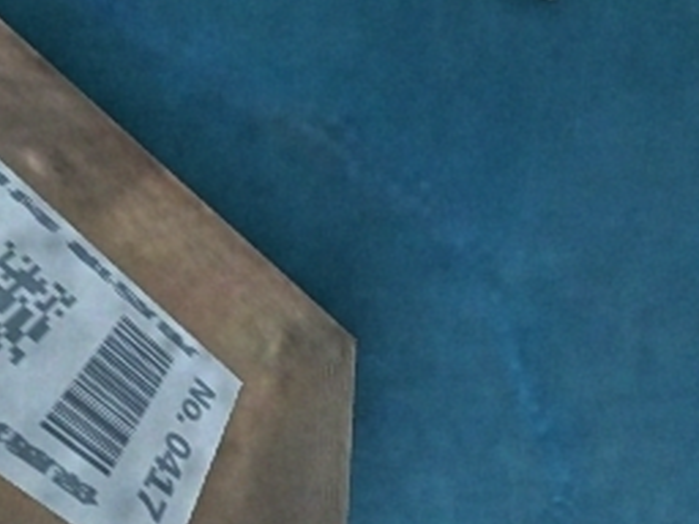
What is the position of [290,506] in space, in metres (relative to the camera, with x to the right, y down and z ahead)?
(-0.011, 0.048, 0.173)

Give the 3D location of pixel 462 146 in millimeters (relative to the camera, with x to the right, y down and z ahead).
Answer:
(31, -31, 224)

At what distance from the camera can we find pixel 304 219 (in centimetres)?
23.5

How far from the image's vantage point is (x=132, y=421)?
152 mm

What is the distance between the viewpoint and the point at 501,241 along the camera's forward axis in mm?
235

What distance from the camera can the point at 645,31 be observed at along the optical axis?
0.210 m

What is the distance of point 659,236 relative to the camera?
0.759ft

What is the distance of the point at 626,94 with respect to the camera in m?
0.216

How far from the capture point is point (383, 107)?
0.221 meters

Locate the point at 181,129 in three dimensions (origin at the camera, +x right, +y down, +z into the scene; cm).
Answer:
(-4.3, -3.5, 22.7)

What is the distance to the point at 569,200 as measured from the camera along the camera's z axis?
22.9cm

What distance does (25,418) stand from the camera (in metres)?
0.134
